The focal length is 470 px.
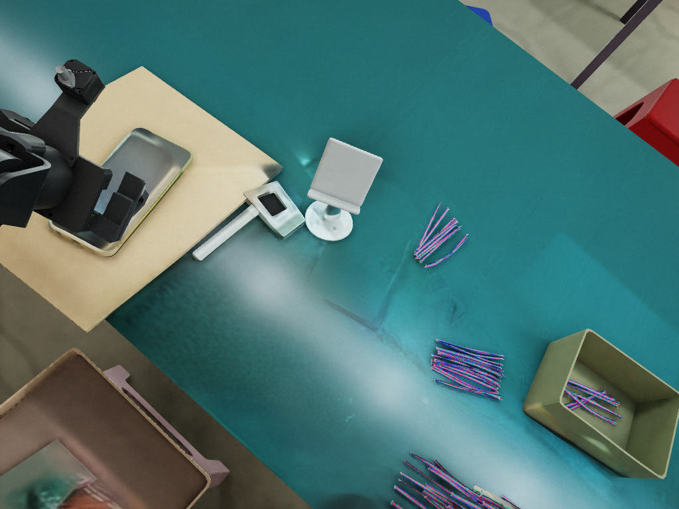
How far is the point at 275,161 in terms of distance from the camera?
679 mm

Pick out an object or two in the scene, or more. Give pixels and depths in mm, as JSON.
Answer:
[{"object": "long white bar", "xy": [209, 249], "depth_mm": 600}, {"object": "white rectangular housing", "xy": [264, 195], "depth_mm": 656}, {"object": "olive-green open box", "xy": [624, 376], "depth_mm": 643}, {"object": "white phone stand", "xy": [346, 172], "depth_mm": 565}]

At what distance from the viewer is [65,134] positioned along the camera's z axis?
40.8cm

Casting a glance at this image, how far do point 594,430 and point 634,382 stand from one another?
13.5cm

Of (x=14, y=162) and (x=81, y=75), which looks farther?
(x=81, y=75)

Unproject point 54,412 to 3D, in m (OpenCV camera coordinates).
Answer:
(-0.464, 0.257, 0.761)

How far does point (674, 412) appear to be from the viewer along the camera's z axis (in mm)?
601

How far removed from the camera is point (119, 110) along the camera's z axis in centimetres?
65.1

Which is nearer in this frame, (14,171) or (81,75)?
(14,171)

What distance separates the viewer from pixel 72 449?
0.745 meters

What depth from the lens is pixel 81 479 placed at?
717 millimetres

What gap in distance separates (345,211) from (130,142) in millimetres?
304

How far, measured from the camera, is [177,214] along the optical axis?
0.607m

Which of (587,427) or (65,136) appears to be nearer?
(65,136)

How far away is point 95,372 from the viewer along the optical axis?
80.7cm

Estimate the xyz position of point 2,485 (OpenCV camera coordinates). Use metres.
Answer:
(-0.499, 0.343, 0.694)

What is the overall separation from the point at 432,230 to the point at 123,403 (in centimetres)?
59.1

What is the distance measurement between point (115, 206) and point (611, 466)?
0.664 m
